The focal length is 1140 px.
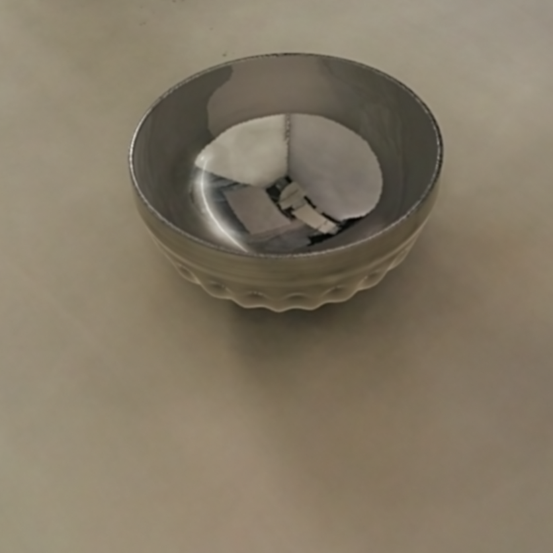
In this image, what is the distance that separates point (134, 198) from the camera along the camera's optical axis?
48.7 cm

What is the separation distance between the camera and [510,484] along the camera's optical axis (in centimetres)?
45.5

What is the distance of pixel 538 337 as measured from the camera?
508 millimetres

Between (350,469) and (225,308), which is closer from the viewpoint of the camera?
(350,469)

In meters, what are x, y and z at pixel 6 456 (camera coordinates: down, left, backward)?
(0.075, 0.113, -0.470)

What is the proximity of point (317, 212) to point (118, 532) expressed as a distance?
0.190 metres

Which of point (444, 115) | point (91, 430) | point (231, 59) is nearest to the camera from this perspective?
point (91, 430)

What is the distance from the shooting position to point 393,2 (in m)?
0.693

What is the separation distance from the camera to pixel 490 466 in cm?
46.1

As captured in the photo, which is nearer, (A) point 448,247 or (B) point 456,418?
(B) point 456,418

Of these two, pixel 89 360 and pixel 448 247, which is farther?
pixel 448 247

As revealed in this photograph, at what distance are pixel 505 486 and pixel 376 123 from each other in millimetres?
187

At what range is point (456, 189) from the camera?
1.892 ft

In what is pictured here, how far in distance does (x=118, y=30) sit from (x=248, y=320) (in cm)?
24.8

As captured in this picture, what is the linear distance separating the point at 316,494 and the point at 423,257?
14.3cm

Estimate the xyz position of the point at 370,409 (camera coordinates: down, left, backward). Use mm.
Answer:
(57, -40, -483)

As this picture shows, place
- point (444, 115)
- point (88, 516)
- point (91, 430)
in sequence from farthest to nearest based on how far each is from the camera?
1. point (444, 115)
2. point (91, 430)
3. point (88, 516)

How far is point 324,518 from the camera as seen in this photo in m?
0.446

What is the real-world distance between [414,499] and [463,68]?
0.943ft

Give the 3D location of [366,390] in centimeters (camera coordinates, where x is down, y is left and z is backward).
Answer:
(4.9, -3.9, -49.0)

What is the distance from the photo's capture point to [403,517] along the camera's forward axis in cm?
44.6

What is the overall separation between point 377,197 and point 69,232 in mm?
153

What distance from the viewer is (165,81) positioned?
2.120 ft
